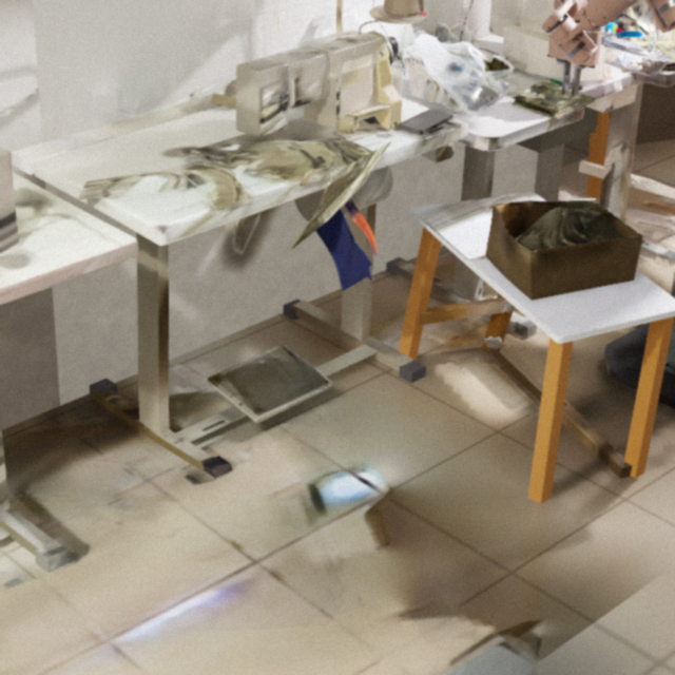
From this vantage point, how far off is the spot at pixel [541, 19]? [meters] A rough figure will do.
=> 4.4 m
what is distance of the camouflage fabric @ [257, 157] to the camera
[meters] A rough figure will do.
=> 3.7 m
How far is the small white table @ [600, 313] from where the picture was taken? [meters] A rough figure will do.
=> 3.7 m
Can you tell how far the black smartphone @ [423, 126] is from the camera? [meters] A rough figure will do.
=> 3.9 m
please estimate depth for the spot at pixel [429, 94]
[meters] A rough figure will do.
=> 4.2 m
